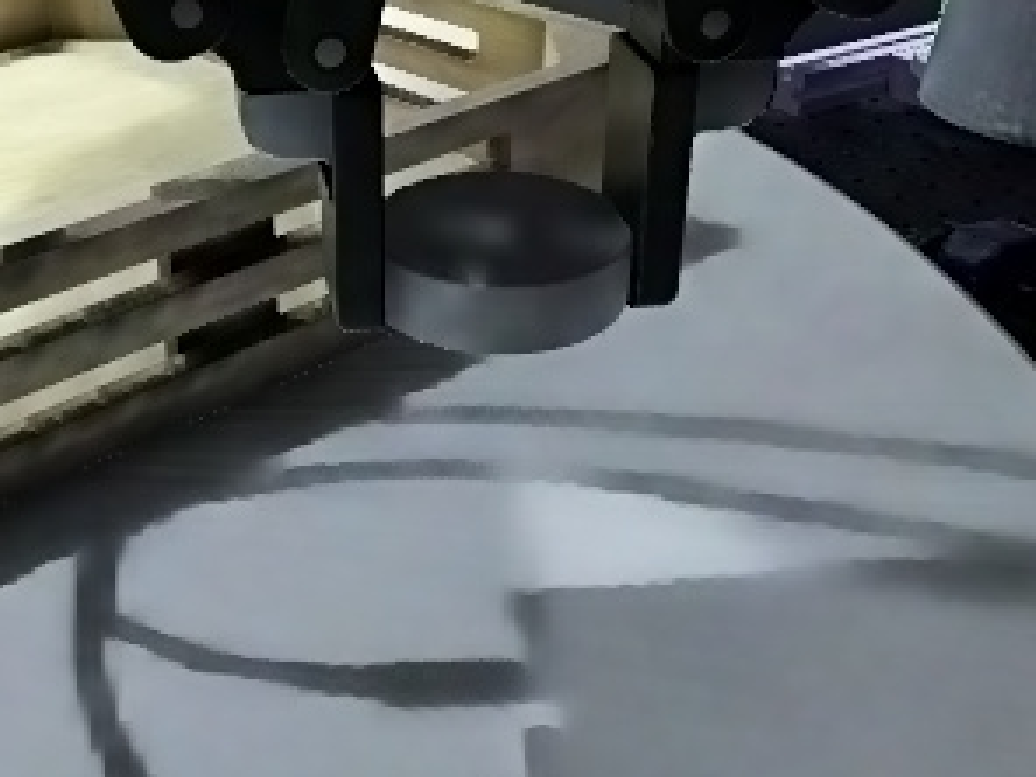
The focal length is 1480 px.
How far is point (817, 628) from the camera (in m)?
0.273
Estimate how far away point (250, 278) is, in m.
0.336
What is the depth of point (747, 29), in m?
0.200
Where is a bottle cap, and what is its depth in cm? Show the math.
Location: (565, 292)
Endpoints: (385, 262), (629, 262)
Span in pixels = 629 - 385 = 244 px
Real span ≈ 3.6 cm
Depth = focal length · real span / span in pixels = 1480 · 3.6 / 244 = 21.8 cm
